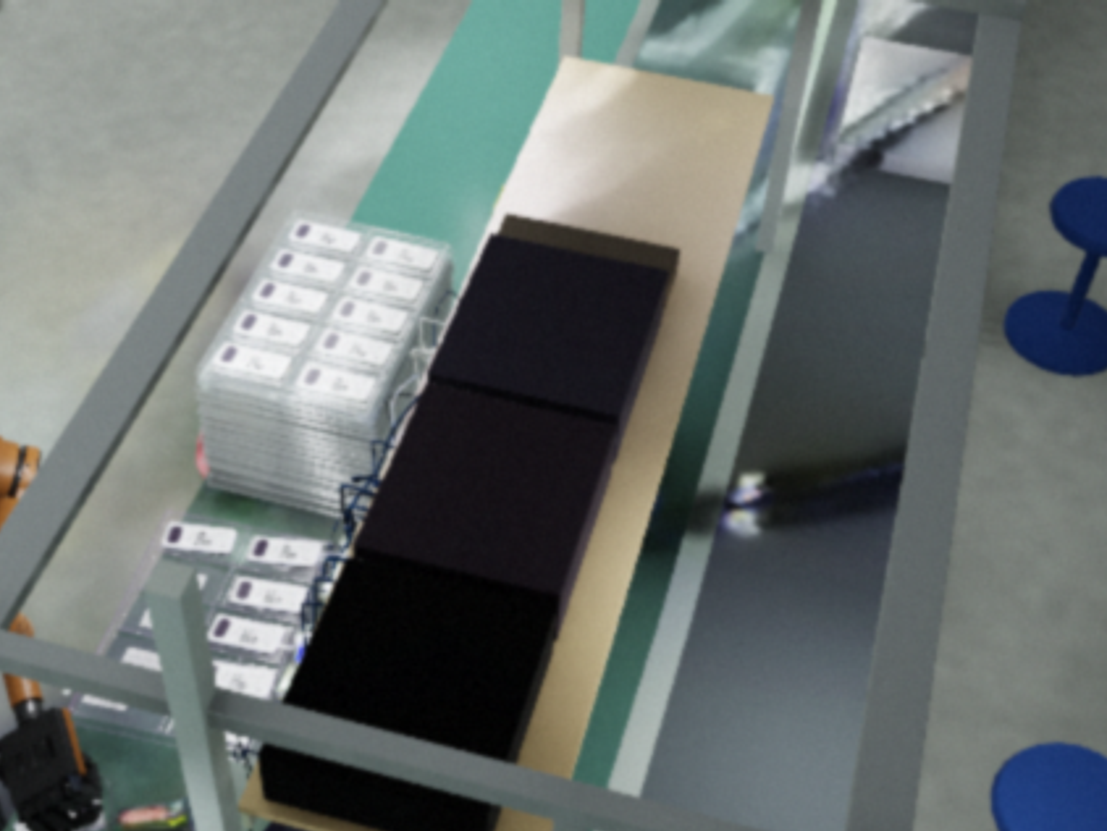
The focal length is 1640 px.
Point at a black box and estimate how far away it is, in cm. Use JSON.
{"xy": [544, 297], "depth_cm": 288.7}
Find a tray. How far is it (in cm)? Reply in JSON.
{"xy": [305, 355], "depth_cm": 313.1}
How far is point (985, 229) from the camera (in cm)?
280.7
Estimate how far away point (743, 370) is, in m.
3.571
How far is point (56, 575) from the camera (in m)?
4.075
